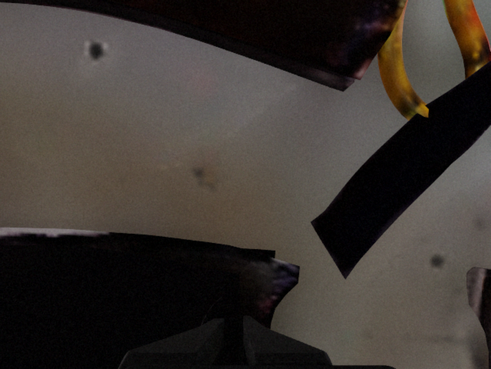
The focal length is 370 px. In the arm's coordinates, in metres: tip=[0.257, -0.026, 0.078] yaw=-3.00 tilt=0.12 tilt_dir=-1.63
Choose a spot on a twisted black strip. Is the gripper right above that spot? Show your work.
Twisted black strip: at (361, 194)
Spot straight below the gripper: (234, 316)
Offset right in the picture ≈ 0.063 m
Offset up in the picture ≈ 0.061 m
Picture right, in the arm's axes = (cos(yaw), sin(yaw)) = (cos(-3.00), sin(-3.00)) = (-0.990, -0.141)
Picture up, in the arm's axes = (-sin(yaw), cos(yaw)) = (0.141, -0.990)
Move = offset right × picture right + offset up × picture up = 0.063 × (-0.990, -0.141) + 0.061 × (0.141, -0.990) = (-0.054, -0.069) m
New position = tip + move = (0.257, -0.026) + (-0.054, -0.069) = (0.203, -0.095) m
Length of the move = √((-0.054)² + (-0.069)²) = 0.088 m
Lined up (within 0.02 m)? 0.088 ≥ 0.02, so no
